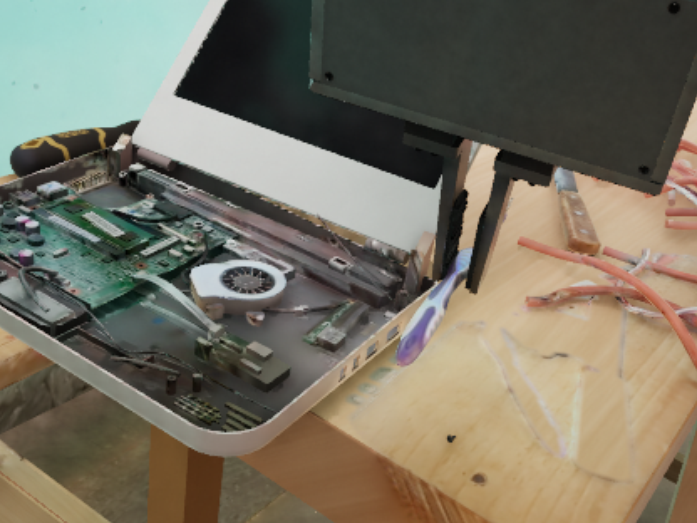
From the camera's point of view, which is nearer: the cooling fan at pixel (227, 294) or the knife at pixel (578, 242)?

the cooling fan

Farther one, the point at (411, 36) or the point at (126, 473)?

the point at (126, 473)

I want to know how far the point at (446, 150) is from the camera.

38.2 cm

